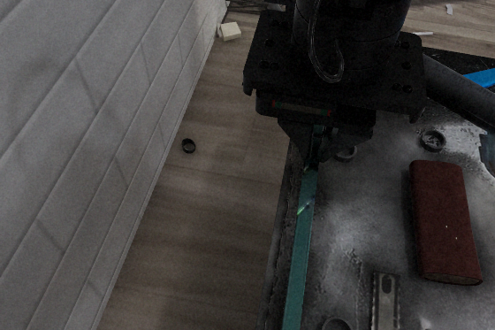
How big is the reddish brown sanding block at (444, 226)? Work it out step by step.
Physical span ≈ 9.5 cm
Endpoints: (438, 161), (451, 284)
Span in the image = √((451 - 438)² + (284 - 161)²) = 124 px
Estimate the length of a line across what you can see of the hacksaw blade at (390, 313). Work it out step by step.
Physical span ≈ 1.9 cm
Endpoints: (372, 313), (400, 313)
Span in the image = 400 - 372 = 28 px
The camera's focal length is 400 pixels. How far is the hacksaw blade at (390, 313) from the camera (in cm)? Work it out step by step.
Depth = focal length · physical span / span in the image = 400 · 1.9 / 28 = 27.1 cm
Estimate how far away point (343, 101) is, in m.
0.217
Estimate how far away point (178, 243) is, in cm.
55.2
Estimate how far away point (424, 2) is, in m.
0.992
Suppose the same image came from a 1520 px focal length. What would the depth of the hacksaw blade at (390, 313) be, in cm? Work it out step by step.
Depth = focal length · physical span / span in the image = 1520 · 1.9 / 28 = 103.1 cm
